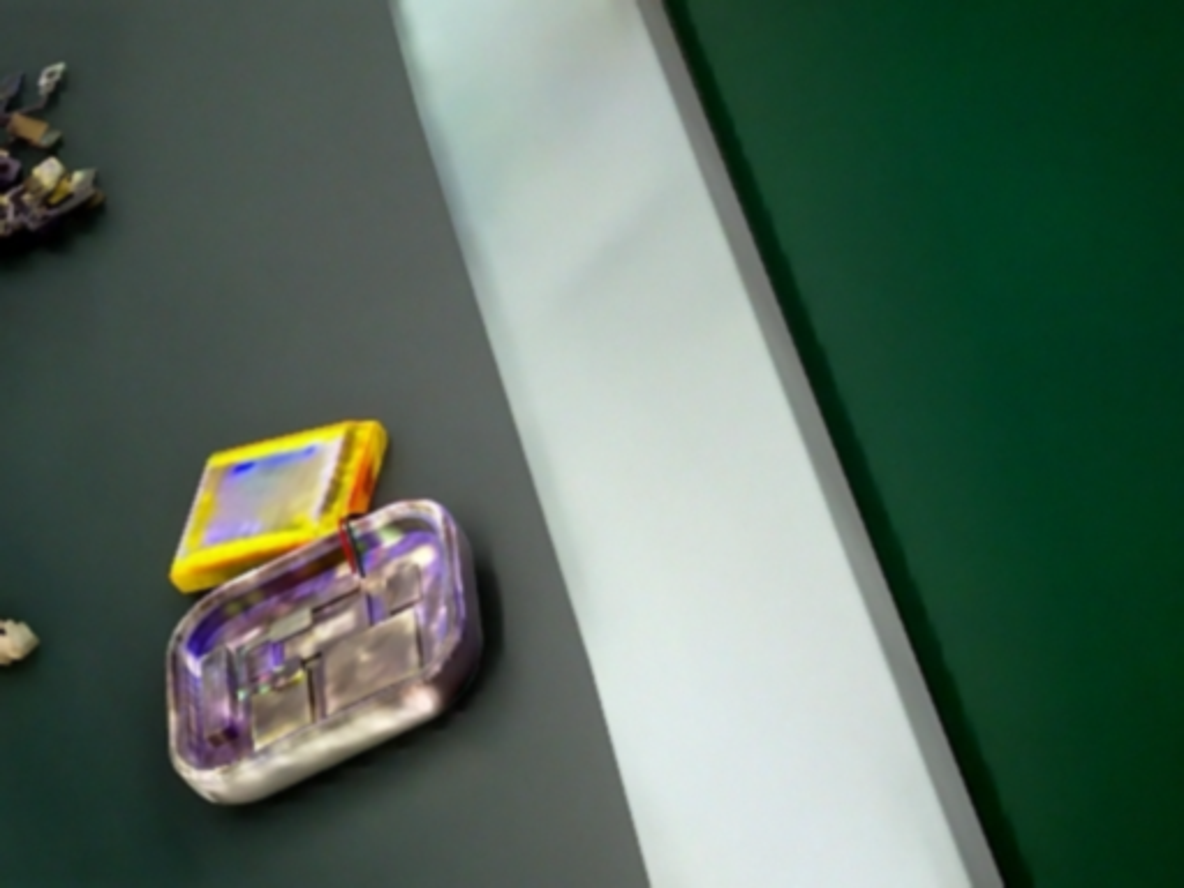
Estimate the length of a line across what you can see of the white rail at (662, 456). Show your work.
Physical size ~ 4.4 cm
Edges: (541, 503), (813, 398)
Apparent size = sqrt((813 - 541)**2 + (503 - 398)**2) = 292 px
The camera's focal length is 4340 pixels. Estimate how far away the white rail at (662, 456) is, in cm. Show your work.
Depth = focal length * physical size / apparent size = 4340 * 4.4 / 292 = 65.4 cm
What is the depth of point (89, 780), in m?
0.66
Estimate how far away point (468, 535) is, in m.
0.65
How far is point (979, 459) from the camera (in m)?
0.64
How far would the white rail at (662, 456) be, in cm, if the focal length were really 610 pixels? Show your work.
Depth = focal length * physical size / apparent size = 610 * 4.4 / 292 = 9.2 cm
